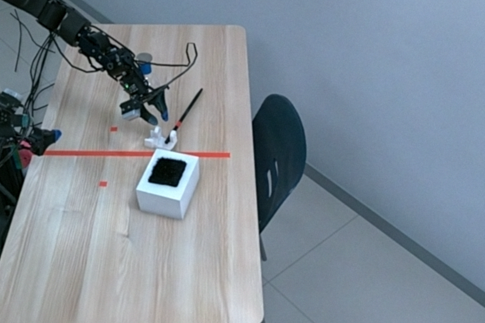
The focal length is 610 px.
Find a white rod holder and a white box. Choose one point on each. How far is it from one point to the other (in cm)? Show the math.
White rod holder: pixel (159, 141), depth ~ 165.7 cm
White box: pixel (148, 195), depth ~ 145.2 cm
Difference across the image ~ 14.5 cm
Depth difference = 165.7 - 145.2 = 20.5 cm
Total distance = sqrt(difference across the image**2 + depth difference**2) = sqrt(14.5**2 + 20.5**2) = 25.1 cm
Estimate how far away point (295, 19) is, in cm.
222.4
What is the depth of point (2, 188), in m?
1.523
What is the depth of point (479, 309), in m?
2.151
